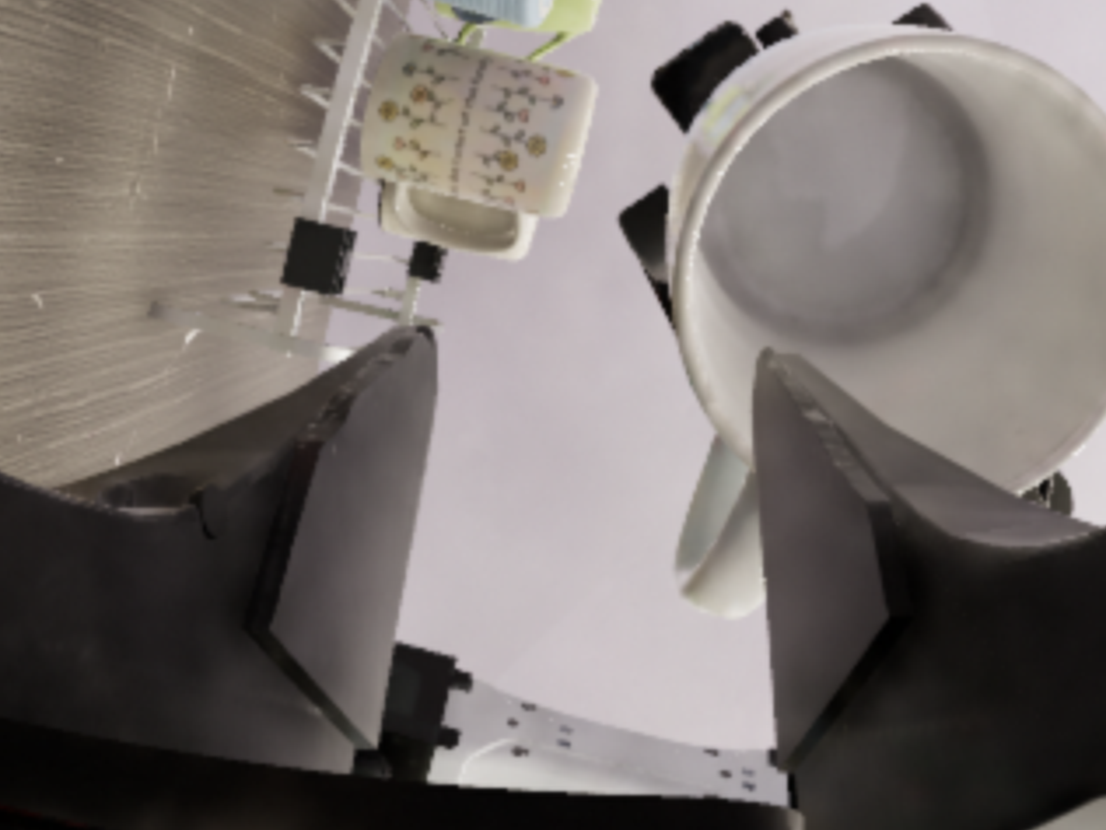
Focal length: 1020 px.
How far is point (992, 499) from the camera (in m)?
0.09
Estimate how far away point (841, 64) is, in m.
0.15
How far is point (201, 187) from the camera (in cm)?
45.0
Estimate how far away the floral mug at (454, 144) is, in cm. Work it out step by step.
True size ≈ 12.1 cm
Endpoints: (364, 122), (576, 175)
Size in the image = √((576 - 364)² + (175 - 122)²) = 219 px
Distance = focal length · true size / size in the image = 1020 · 12.1 / 219 = 56.4 cm
